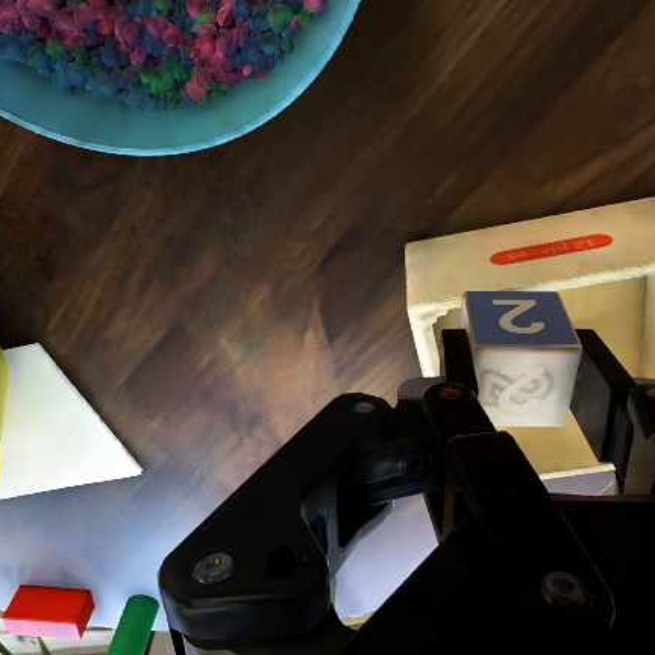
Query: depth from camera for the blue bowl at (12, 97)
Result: about 20.1 centimeters
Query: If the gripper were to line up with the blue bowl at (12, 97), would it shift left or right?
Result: left
